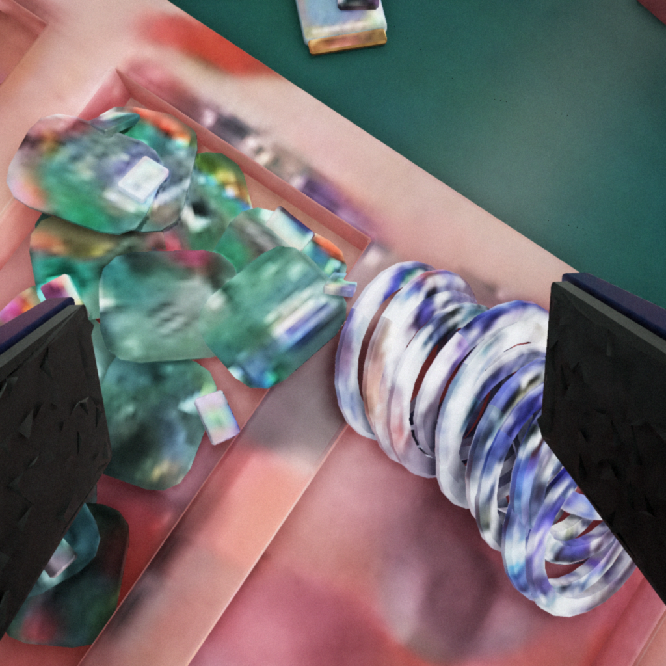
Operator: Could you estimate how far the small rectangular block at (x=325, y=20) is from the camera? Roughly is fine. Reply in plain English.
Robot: The range from the camera to the small rectangular block at (x=325, y=20) is 0.20 m.
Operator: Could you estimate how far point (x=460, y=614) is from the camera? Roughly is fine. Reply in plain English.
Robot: The range from the camera to point (x=460, y=614) is 0.17 m.
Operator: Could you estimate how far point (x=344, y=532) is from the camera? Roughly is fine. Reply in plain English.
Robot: The range from the camera to point (x=344, y=532) is 0.17 m.
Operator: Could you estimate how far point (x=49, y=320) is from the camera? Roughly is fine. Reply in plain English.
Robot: The range from the camera to point (x=49, y=320) is 0.08 m.
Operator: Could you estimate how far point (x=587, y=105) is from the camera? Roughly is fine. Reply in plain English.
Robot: The range from the camera to point (x=587, y=105) is 0.20 m.
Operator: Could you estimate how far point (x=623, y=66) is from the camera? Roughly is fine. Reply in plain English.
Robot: The range from the camera to point (x=623, y=66) is 0.20 m.
